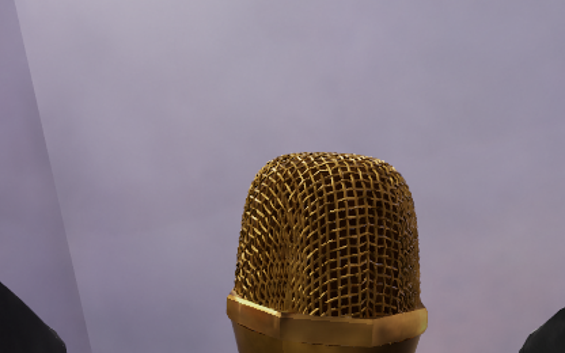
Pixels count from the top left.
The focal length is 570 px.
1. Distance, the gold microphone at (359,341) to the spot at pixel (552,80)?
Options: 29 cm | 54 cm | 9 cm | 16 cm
54 cm
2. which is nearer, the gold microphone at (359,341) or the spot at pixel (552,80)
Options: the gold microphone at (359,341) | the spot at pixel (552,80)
the gold microphone at (359,341)
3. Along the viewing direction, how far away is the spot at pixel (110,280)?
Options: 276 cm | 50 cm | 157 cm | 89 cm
89 cm
